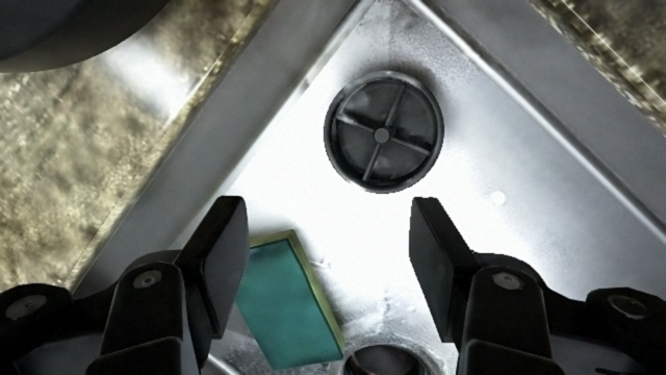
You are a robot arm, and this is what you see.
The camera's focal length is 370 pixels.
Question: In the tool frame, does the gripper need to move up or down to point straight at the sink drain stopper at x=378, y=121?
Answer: down

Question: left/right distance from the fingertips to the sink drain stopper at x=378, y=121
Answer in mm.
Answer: right by 35 mm

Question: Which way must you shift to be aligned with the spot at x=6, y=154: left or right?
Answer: left

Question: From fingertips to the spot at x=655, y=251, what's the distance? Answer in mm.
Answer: roughly 306 mm

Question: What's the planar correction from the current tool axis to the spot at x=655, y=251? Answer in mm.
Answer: right by 251 mm, down by 108 mm

